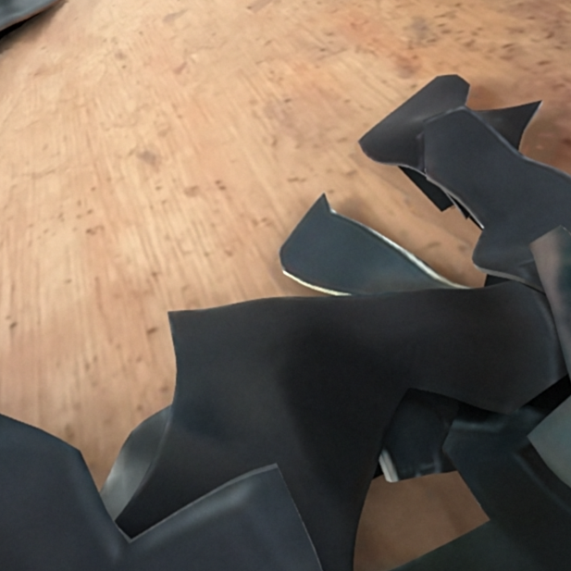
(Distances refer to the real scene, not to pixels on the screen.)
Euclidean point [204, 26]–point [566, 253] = 8.2 inches.
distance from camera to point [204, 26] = 10.3 inches.
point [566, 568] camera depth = 3.6 inches.
